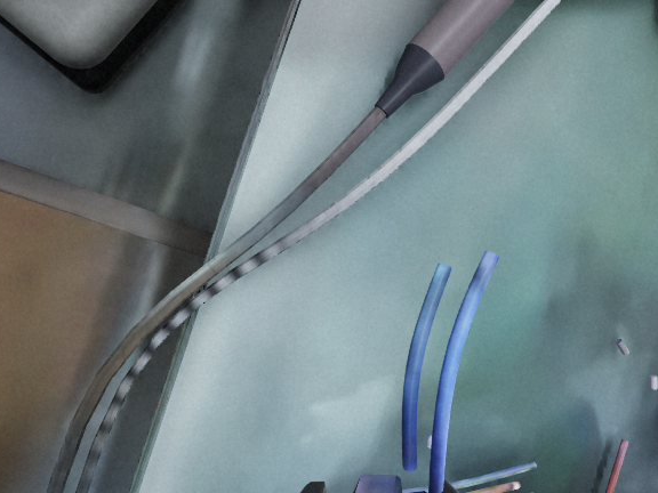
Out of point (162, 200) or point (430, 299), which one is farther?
point (162, 200)

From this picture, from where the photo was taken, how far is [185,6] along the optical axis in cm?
89.4

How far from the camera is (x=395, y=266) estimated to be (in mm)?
197

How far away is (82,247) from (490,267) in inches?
16.55

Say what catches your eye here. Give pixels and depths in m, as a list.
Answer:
- thin grey cord (426,132): 0.182 m
- cable (113,364): 0.178 m
- soldering iron (431,46): 0.176 m

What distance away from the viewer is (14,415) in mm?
456

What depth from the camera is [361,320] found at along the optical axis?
0.196m

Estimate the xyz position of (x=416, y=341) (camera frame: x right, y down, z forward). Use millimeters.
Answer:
(13, 14, 91)

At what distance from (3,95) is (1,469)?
584mm

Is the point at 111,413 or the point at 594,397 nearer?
the point at 111,413

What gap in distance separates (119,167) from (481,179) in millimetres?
782

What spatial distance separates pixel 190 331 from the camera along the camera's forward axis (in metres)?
0.186

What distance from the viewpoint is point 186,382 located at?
0.187 m

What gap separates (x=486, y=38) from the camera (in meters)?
0.197

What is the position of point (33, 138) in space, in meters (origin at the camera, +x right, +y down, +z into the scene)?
(-0.411, -0.150, 0.869)

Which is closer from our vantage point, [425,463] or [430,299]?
[430,299]

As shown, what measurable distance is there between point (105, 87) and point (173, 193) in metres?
0.176

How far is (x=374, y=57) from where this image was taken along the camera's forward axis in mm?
191
